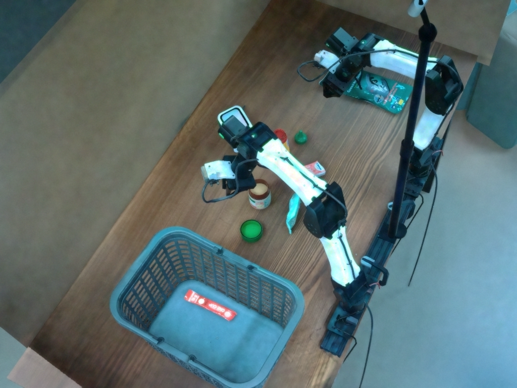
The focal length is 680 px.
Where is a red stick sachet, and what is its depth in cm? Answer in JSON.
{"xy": [212, 306], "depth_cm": 191.8}
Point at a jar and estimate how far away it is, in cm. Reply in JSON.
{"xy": [255, 196], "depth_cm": 205.1}
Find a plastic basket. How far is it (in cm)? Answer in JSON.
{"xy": [241, 345], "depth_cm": 186.3}
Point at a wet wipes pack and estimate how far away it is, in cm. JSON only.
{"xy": [294, 213], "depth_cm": 201.9}
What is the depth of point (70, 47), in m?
1.56
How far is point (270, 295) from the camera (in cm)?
176.4
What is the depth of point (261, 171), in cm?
218.8
